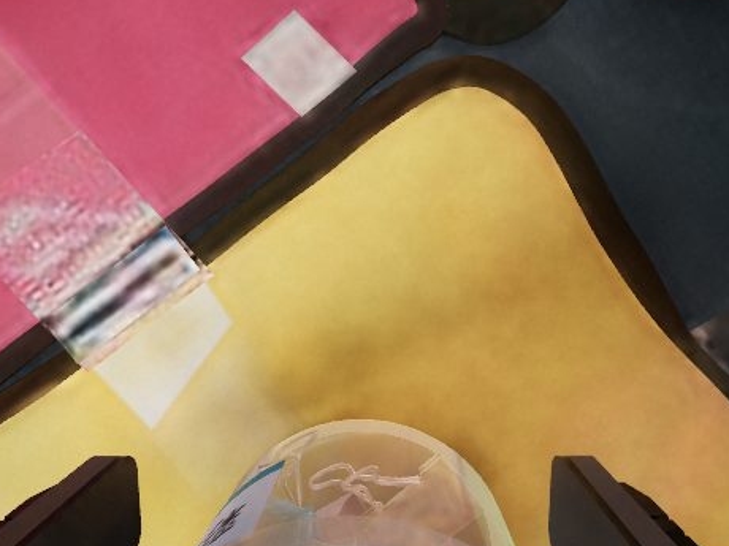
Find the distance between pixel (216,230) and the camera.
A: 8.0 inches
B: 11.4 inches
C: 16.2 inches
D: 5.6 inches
D
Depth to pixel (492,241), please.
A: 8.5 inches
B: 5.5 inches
B
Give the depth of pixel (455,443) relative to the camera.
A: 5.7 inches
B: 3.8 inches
A
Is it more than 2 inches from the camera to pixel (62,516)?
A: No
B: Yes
B
